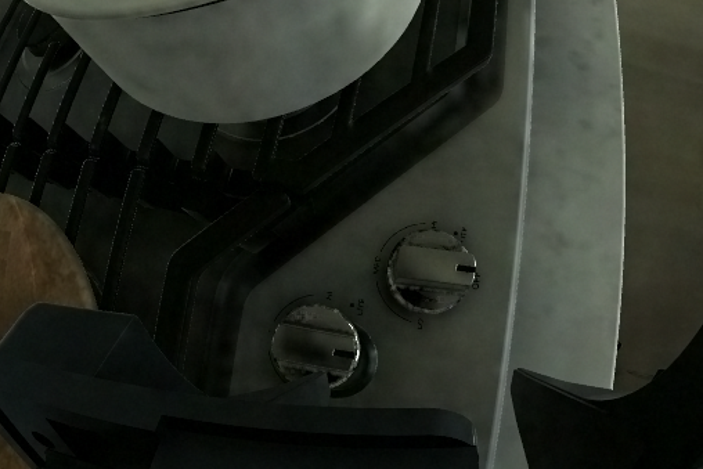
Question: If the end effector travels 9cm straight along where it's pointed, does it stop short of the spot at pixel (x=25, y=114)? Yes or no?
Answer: Yes.

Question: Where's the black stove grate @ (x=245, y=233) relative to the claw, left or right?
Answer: left

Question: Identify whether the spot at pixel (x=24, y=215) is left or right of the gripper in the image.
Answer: left

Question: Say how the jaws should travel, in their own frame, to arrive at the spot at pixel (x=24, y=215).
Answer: 21.5cm left / 2.3cm up / 6.7cm forward.

